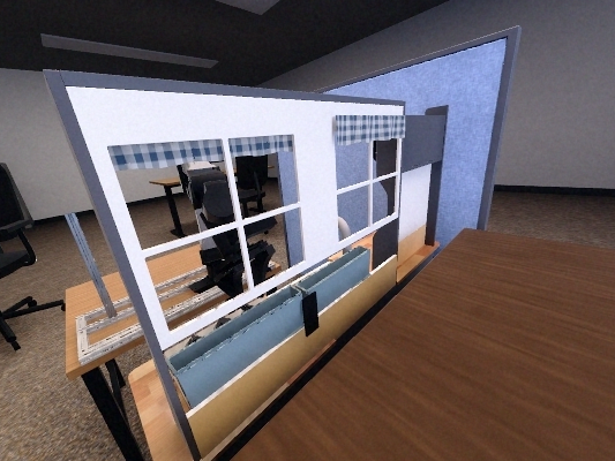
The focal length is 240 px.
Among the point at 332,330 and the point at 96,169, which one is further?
the point at 332,330

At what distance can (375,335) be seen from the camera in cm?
39.0

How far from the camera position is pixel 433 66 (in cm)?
91.2

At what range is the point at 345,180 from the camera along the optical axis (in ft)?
4.352

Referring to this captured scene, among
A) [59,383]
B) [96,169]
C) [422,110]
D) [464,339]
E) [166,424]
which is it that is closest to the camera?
[96,169]

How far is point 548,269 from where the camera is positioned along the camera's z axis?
1.767 feet

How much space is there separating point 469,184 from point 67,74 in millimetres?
1111

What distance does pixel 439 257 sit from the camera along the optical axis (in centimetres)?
62.0

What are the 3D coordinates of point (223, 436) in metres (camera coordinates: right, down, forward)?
(-0.140, 0.338, 0.387)

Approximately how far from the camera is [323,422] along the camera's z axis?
274 mm

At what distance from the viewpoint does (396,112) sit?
60.4cm

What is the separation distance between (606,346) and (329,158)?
1.573ft

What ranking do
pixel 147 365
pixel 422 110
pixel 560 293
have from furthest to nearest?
pixel 422 110 > pixel 147 365 > pixel 560 293

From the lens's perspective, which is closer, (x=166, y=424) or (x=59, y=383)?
(x=166, y=424)

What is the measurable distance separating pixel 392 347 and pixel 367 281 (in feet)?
0.947

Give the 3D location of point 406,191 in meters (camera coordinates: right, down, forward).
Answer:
(0.324, -0.129, 0.818)

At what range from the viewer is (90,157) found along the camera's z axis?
21.3 centimetres

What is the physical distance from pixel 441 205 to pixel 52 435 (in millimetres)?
1811

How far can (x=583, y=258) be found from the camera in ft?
1.865

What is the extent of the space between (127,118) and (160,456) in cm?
49.6

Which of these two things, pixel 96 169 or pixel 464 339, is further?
pixel 464 339

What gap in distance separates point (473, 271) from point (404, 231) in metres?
0.328

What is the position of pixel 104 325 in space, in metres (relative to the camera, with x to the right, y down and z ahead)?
(-0.596, 0.277, 0.667)
